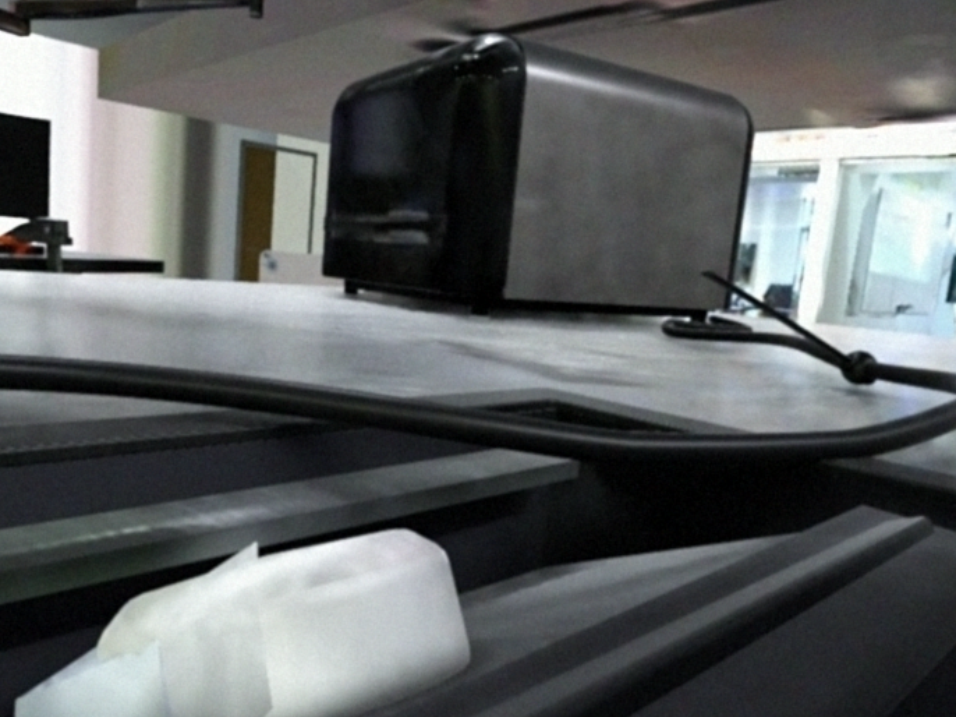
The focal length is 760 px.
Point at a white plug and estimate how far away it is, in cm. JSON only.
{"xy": [353, 596], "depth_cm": 7.5}
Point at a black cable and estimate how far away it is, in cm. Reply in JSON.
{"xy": [463, 424], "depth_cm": 12.4}
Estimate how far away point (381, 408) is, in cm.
12.5
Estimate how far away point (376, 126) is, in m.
0.583
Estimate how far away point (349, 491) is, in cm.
13.1
